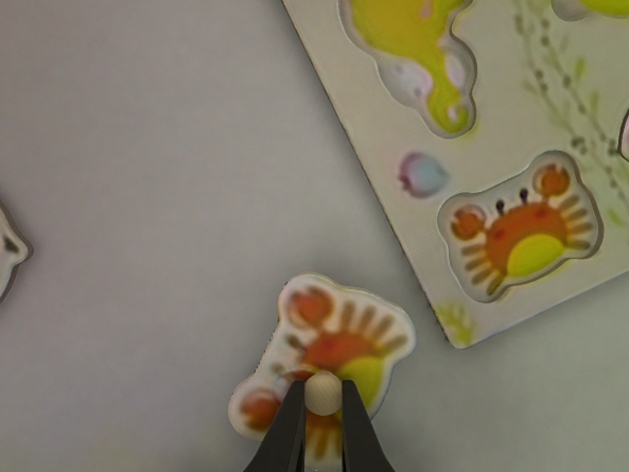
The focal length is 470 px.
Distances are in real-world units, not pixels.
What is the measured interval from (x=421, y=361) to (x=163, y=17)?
161 millimetres

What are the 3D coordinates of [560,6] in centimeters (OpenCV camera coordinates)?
(8.9, -8.3, 16.8)

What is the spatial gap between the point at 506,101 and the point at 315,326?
0.351 feet

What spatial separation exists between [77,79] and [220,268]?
8.5 cm

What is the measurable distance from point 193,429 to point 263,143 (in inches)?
4.60

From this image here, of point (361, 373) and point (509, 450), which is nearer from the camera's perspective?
point (361, 373)

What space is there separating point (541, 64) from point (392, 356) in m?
0.117

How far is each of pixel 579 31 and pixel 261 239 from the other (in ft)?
0.452

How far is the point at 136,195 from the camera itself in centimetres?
17.8

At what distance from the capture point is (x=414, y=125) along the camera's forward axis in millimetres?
169

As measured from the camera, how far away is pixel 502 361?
0.184 m

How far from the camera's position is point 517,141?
169 mm

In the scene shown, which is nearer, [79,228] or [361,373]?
[361,373]

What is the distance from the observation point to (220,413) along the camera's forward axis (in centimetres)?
18.7

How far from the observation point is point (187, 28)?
0.172 meters

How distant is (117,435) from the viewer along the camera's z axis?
188 millimetres

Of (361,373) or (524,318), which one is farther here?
(524,318)

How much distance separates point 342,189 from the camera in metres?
0.178

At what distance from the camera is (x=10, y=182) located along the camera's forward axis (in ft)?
0.584

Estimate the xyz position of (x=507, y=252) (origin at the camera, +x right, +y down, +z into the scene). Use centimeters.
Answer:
(7.5, 0.7, 17.7)

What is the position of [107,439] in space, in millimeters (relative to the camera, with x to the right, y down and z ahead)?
(-83, 82, 188)
